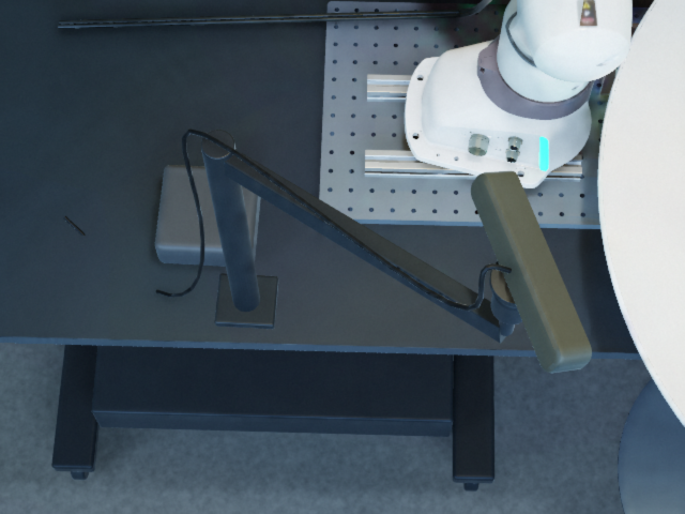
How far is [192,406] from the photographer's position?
2.453m

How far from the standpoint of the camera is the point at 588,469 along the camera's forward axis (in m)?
2.601

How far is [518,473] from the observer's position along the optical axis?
8.532 ft

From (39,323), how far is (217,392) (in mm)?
721

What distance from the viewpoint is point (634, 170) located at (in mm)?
1611

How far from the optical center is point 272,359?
97.78 inches

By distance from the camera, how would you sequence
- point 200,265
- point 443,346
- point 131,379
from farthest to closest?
point 131,379 → point 443,346 → point 200,265

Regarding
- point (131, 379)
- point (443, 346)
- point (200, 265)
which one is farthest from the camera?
point (131, 379)

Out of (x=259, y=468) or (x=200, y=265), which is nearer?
(x=200, y=265)

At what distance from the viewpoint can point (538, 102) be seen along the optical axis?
5.468 ft

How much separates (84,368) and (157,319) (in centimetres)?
84.2

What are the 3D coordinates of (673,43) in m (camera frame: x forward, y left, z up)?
(1.674, -0.368, 0.238)

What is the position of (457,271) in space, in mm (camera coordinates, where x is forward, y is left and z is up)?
(1793, -137, -17)

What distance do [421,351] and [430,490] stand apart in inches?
34.47

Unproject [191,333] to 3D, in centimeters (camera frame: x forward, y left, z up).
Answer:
(176.6, 17.8, -9.0)

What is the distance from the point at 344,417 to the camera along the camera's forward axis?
244.4 centimetres

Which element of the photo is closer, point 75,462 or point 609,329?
point 609,329

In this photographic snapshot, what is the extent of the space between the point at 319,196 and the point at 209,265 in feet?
0.518

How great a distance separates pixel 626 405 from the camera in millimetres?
2646

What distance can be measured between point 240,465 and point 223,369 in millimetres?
226

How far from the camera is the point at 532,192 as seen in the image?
1.818 metres

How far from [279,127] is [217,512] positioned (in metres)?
0.942

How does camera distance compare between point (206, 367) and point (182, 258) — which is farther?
point (206, 367)
